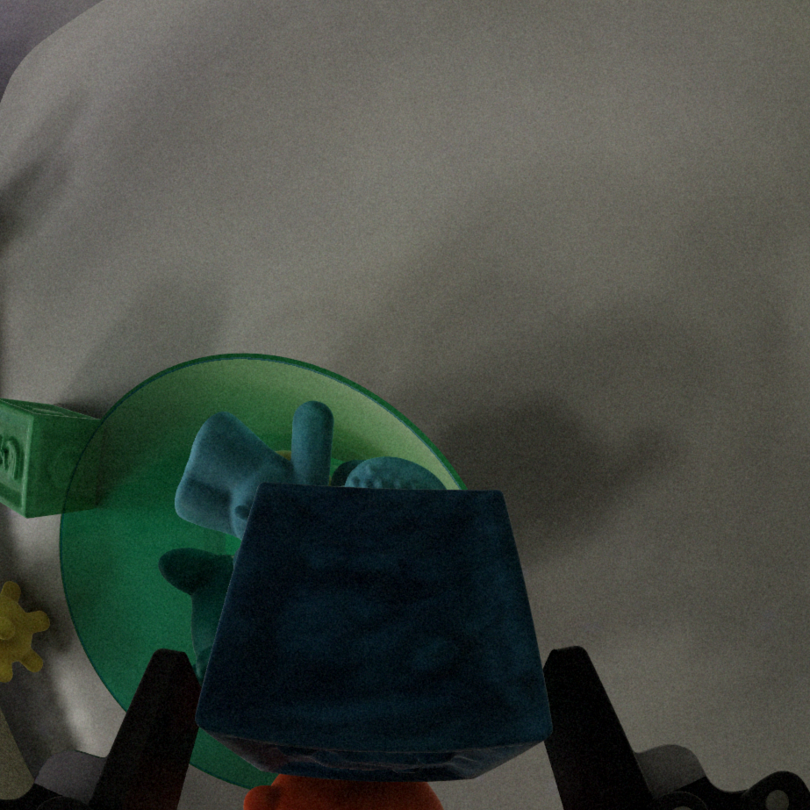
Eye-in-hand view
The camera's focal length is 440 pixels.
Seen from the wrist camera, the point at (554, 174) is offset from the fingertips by ten centimetres right.
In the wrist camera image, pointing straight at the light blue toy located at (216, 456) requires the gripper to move up.
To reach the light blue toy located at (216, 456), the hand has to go left.
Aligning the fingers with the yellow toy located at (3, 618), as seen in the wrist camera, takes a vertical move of eleven centimetres down.
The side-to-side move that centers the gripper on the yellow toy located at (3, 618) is twenty-two centimetres left.
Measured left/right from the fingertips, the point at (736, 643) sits twenty centimetres right.
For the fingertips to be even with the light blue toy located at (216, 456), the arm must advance six centimetres.
